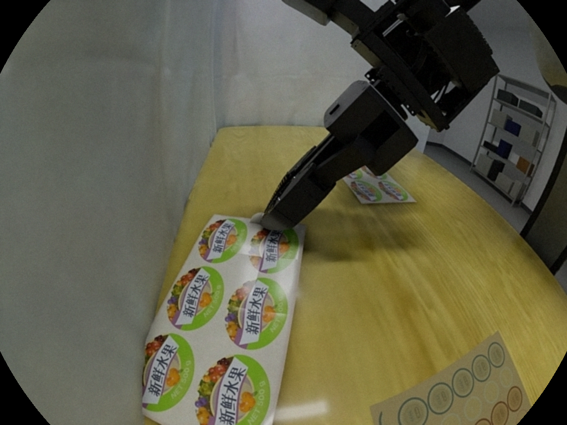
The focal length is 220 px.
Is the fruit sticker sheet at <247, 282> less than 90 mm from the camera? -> No.
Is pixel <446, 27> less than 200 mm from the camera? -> Yes.
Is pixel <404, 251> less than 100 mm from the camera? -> No.
